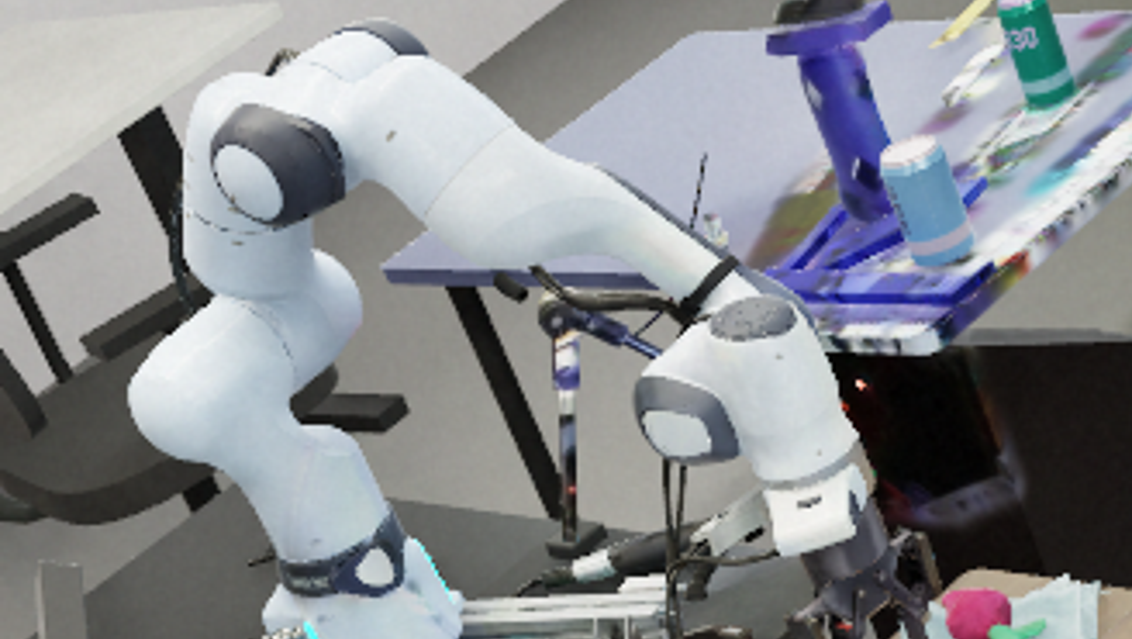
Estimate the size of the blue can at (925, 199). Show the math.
Actual span ~ 14.0 cm
Endpoints: (904, 140), (950, 265)
Apparent span = sqrt((950 - 904)**2 + (265 - 140)**2) = 133 px
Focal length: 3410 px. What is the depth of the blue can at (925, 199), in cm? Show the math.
Depth = focal length * actual span / apparent span = 3410 * 14.0 / 133 = 358.9 cm
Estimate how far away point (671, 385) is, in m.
2.729
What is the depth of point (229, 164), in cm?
275.4
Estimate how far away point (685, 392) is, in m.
2.720
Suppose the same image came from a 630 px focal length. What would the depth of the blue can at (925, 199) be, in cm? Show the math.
Depth = focal length * actual span / apparent span = 630 * 14.0 / 133 = 66.3 cm
